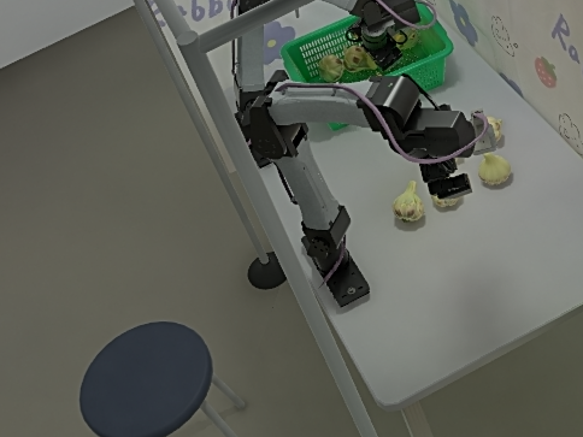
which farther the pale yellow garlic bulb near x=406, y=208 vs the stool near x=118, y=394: stool
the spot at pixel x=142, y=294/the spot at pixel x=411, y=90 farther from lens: spot at pixel x=142, y=294
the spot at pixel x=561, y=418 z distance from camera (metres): 2.40
